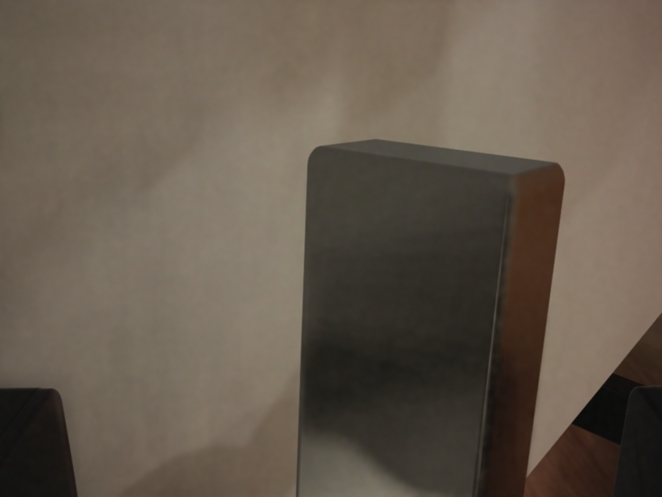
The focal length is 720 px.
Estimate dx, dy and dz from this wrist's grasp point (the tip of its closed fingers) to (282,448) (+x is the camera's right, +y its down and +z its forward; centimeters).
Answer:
(-1.2, 2.1, 7.6)

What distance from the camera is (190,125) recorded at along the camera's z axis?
114mm

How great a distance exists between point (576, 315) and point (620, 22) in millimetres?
117

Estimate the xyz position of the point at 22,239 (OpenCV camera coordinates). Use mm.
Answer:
(-40, -1, 94)

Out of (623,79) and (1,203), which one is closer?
(1,203)

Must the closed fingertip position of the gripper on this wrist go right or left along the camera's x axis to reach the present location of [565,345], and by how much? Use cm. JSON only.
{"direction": "right", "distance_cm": 9.5}

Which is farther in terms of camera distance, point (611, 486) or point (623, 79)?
point (611, 486)

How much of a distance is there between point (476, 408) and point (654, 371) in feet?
3.443

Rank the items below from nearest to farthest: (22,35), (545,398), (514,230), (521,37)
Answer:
(514,230)
(22,35)
(521,37)
(545,398)

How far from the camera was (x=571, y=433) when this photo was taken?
1102mm

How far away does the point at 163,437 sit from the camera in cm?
12.2

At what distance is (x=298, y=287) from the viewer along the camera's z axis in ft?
0.473

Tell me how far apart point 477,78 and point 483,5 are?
1.8cm

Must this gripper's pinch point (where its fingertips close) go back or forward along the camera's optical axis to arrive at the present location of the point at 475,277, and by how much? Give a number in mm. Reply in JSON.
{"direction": "back", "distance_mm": 17}

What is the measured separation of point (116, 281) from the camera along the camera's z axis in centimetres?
10.8

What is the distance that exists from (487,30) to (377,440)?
0.148 m

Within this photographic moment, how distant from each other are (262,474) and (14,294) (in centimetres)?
7.0

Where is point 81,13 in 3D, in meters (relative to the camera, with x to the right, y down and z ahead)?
(-0.033, -0.031, 0.095)

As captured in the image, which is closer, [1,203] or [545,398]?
[1,203]

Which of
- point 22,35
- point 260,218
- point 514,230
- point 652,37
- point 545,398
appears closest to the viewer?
point 514,230

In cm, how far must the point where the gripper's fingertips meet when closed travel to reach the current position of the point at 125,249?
5.1

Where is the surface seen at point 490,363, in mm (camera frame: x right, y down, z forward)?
(13, 9, 58)

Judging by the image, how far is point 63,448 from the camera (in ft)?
0.220

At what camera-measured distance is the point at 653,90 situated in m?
0.333

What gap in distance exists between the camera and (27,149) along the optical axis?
0.092m

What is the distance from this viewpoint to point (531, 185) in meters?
0.056
